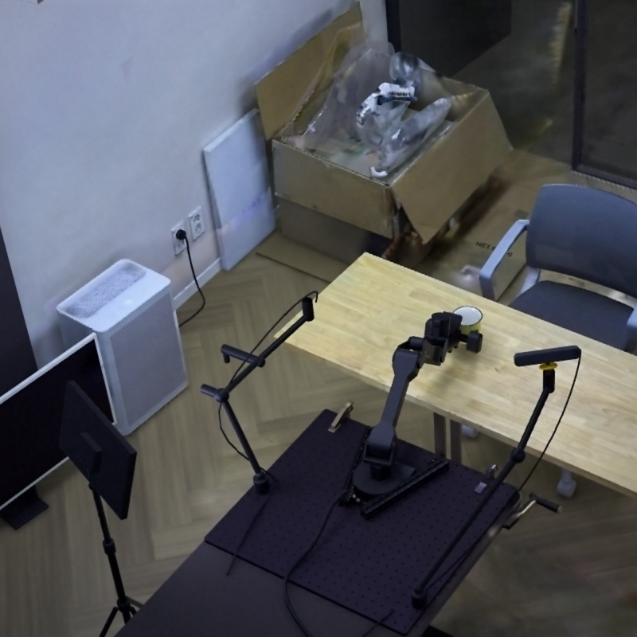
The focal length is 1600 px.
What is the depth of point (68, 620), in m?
5.202
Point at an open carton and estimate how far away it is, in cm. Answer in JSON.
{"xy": [396, 125], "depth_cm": 627.2}
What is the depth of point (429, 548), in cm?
433.7
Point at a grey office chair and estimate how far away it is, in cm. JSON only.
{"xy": [572, 235], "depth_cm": 549.5}
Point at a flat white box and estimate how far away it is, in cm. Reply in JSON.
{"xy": [252, 198], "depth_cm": 651.2}
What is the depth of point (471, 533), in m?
4.372
